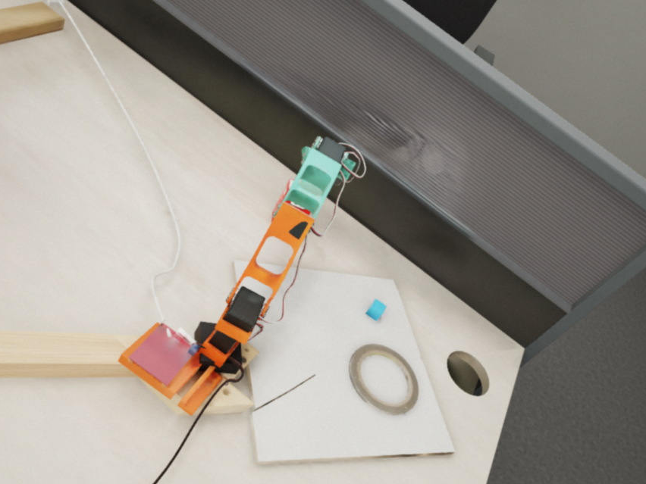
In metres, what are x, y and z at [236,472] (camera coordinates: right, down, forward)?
(-0.094, 0.254, 0.663)

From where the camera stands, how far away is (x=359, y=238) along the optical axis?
102.7 centimetres

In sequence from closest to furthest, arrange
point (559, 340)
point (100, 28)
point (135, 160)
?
point (135, 160) < point (100, 28) < point (559, 340)

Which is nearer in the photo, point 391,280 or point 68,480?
point 68,480

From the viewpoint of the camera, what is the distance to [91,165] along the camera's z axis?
2.847 ft

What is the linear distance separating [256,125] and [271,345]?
0.437 meters

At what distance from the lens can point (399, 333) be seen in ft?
2.966

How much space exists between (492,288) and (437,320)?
11.5cm

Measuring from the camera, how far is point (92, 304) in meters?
0.722

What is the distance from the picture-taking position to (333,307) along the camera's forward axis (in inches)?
34.61

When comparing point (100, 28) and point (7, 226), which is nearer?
point (7, 226)

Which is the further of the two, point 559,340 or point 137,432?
point 559,340

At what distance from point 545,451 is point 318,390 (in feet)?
4.758

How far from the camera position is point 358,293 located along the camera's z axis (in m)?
0.922

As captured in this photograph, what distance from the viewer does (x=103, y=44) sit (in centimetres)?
106.9

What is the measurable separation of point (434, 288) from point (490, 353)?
0.463ft

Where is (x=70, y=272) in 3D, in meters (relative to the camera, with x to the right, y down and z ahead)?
(-0.306, 0.037, 0.738)

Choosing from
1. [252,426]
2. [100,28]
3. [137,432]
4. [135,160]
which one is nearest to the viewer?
[137,432]

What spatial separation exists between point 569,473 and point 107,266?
1719 mm

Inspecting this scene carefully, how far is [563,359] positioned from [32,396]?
2.092m

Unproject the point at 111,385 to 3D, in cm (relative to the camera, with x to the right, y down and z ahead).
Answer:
(-23.2, 15.8, 66.7)

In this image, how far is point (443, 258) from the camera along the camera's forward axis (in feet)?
3.337

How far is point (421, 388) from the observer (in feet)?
2.785
